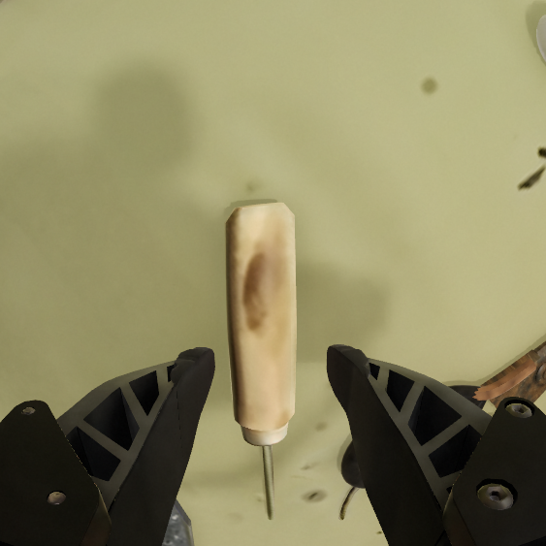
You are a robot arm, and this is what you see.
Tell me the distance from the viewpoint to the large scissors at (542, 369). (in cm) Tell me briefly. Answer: Somewhere near 15.1 centimetres.
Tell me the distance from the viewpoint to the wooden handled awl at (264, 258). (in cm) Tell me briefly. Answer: Somewhere near 11.6 centimetres.
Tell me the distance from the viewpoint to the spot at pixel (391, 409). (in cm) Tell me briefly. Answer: Somewhere near 7.0 centimetres.
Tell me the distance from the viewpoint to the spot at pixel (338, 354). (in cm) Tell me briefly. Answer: Somewhere near 10.9 centimetres.
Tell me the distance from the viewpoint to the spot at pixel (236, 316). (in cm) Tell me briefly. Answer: Somewhere near 12.4 centimetres.
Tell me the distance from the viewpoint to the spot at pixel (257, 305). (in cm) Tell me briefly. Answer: Somewhere near 12.0 centimetres.
